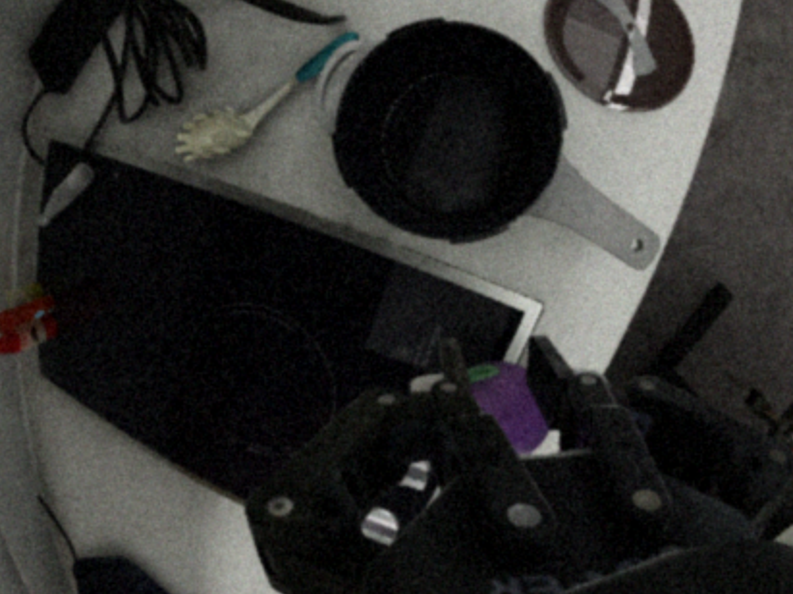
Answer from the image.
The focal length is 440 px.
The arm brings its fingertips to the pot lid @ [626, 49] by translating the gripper 4.4 in to the right, 6.4 in up and 4.6 in forward.
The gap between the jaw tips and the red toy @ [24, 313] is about 17.5 in.
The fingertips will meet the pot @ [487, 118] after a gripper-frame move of 0.8 in to the right, 4.2 in up and 5.4 in forward.
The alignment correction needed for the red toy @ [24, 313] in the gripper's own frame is 16.4 in to the left and 1.3 in down.
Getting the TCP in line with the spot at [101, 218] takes 12.3 in to the left and 1.8 in up.
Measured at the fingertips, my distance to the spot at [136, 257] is 12.7 in.
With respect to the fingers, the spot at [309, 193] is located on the left.
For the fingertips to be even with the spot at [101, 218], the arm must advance 7.1 in.
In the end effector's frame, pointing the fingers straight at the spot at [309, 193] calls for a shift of 4.1 in to the left and 2.1 in up.
